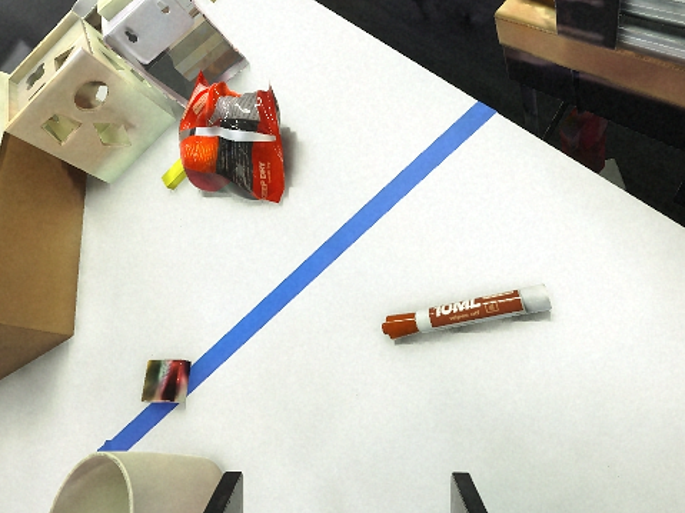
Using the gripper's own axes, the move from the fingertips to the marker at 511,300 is 11.2 centimetres right, 5.2 centimetres up and 10.4 centimetres forward.
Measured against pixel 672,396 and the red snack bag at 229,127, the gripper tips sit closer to pixel 672,396.
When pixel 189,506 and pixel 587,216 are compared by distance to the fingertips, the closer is pixel 189,506.
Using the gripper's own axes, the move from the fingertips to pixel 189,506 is 11.2 centimetres left, 9.5 centimetres down and 10.8 centimetres forward.
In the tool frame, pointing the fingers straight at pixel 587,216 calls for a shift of 17.3 centimetres right and 11.0 centimetres up.
